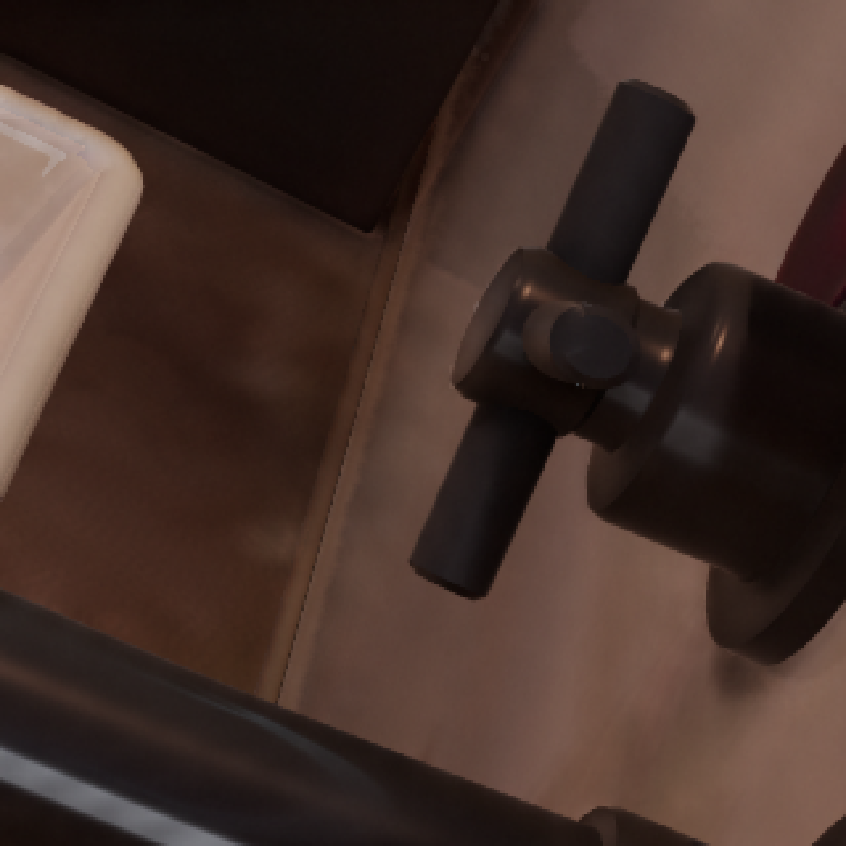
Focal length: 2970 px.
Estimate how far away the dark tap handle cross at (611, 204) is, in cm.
37.1
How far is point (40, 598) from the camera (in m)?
0.726
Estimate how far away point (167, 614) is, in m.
0.745
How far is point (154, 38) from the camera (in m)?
0.882
